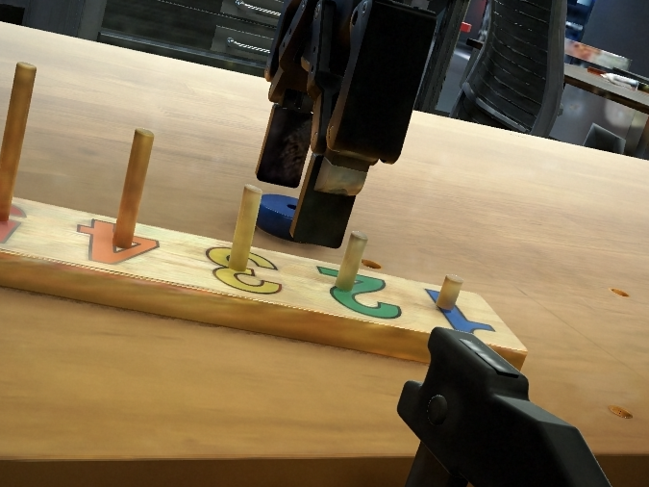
Operator: Camera distance of the point at (197, 0)? Report lengths in centimetres. Leave out the unit.
Robot: 181.7
Operator: Need depth of the wooden peg rack near (43, 262) from the camera. Report lengths in centimetres. Leave out the unit.
Robot: 30.7
Operator: In this picture, how far from the camera is the point at (377, 191)? Report lengths in centimetres. Leave out the unit.
Robot: 58.1
Operator: what is distance of the point at (132, 99) to the camera
Report lengths in centimetres. Leave out the unit.
Robot: 62.5
Operator: Which sits further from the lens, the point at (89, 123) or the point at (90, 229)?
Robot: point at (89, 123)
Operator: Distance of the point at (377, 191) relative to the wooden peg rack near (43, 262)? Report lengths in centimetres. Leave out the unit.
Robot: 30.1
Operator: What's the distance between the point at (186, 178) and the point at (89, 123)? Report lengths in centimetres. Leave out the unit.
Robot: 8.4
